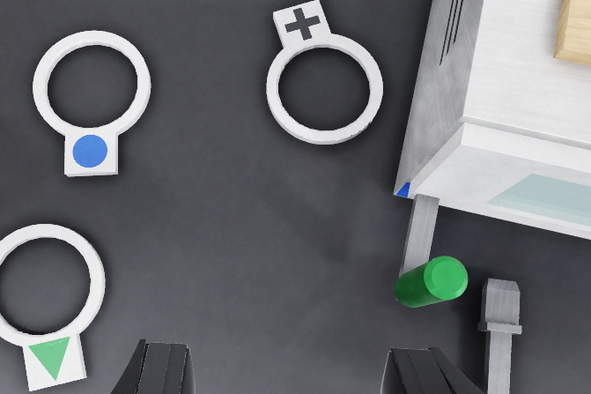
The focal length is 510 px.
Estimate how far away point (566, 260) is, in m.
0.257
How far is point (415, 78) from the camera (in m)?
0.274
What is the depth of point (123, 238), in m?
0.259
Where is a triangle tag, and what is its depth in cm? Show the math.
Position in the image: (55, 348)
Edges: (27, 226), (64, 382)
Size in pixels = √((64 - 27)² + (382 - 226)²) = 160 px
Actual size ≈ 7.9 cm
Distance from the camera = focal length · actual size / size in pixels = 510 · 7.9 / 160 = 25.2 cm
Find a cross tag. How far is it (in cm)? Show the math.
Position in the image: (306, 24)
Edges: (268, 72), (380, 72)
Size in pixels = 380 - 268 = 112 px
Actual size ≈ 5.9 cm
Distance from the camera = focal length · actual size / size in pixels = 510 · 5.9 / 112 = 26.9 cm
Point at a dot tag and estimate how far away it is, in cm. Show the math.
Position in the image: (84, 156)
Edges: (35, 103), (146, 103)
Size in pixels = 146 - 35 = 111 px
Actual size ≈ 5.8 cm
Distance from the camera = focal length · actual size / size in pixels = 510 · 5.8 / 111 = 26.6 cm
